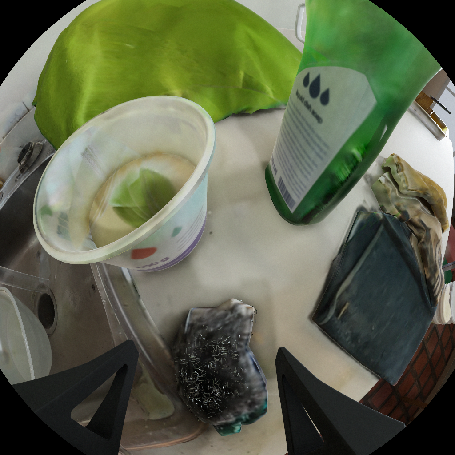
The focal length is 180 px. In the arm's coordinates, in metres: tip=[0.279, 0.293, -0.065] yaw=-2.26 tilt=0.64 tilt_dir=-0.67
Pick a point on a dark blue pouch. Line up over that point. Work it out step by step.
Dark blue pouch: at (360, 290)
Spot straight below the gripper: (207, 347)
Offset right in the picture ~ 0.120 m
Offset up in the picture ~ 0.030 m
Picture right, in the arm's axes = (cos(yaw), sin(yaw)) = (cos(-2.26), sin(-2.26)) = (-0.636, -0.772)
Picture up, in the arm's axes = (-sin(yaw), cos(yaw)) = (0.772, -0.636)
Move = offset right * picture right + offset up * picture up = 0.120 * (-0.636, -0.772) + 0.030 * (0.772, -0.636) = (-0.053, -0.112) m
New position = tip + move = (0.279, 0.293) + (-0.053, -0.112) = (0.226, 0.181) m
Length of the move = sqrt((-0.053)**2 + (-0.112)**2) = 0.124 m
Lined up before the move (within 0.02 m)? 0.124 >= 0.02, so no
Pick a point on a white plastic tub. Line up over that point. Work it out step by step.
White plastic tub: at (153, 205)
Spot straight below the gripper: (207, 347)
Offset right in the picture ~ -0.041 m
Offset up in the picture ~ 0.096 m
Picture right, in the arm's axes = (cos(yaw), sin(yaw)) = (cos(-2.26), sin(-2.26)) = (-0.636, -0.772)
Picture up, in the arm's axes = (-sin(yaw), cos(yaw)) = (0.772, -0.636)
Move = offset right * picture right + offset up * picture up = -0.041 * (-0.636, -0.772) + 0.096 * (0.772, -0.636) = (0.100, -0.029) m
New position = tip + move = (0.279, 0.293) + (0.100, -0.029) = (0.379, 0.264) m
Length of the move = sqrt(0.100**2 + (-0.029)**2) = 0.104 m
Lined up before the move (within 0.02 m)? 0.104 >= 0.02, so no
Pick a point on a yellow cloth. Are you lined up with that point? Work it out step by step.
Yellow cloth: at (418, 183)
Spot straight below the gripper: (207, 347)
Offset right in the picture ~ 0.228 m
Offset up in the picture ~ 0.126 m
Picture right, in the arm's axes = (cos(yaw), sin(yaw)) = (cos(-2.26), sin(-2.26)) = (-0.636, -0.772)
Picture up, in the arm's axes = (-sin(yaw), cos(yaw)) = (0.772, -0.636)
Move = offset right * picture right + offset up * picture up = 0.228 * (-0.636, -0.772) + 0.126 * (0.772, -0.636) = (-0.048, -0.256) m
New position = tip + move = (0.279, 0.293) + (-0.048, -0.256) = (0.231, 0.037) m
Length of the move = sqrt((-0.048)**2 + (-0.256)**2) = 0.260 m
Lined up (within 0.02 m)? 0.260 >= 0.02, so no
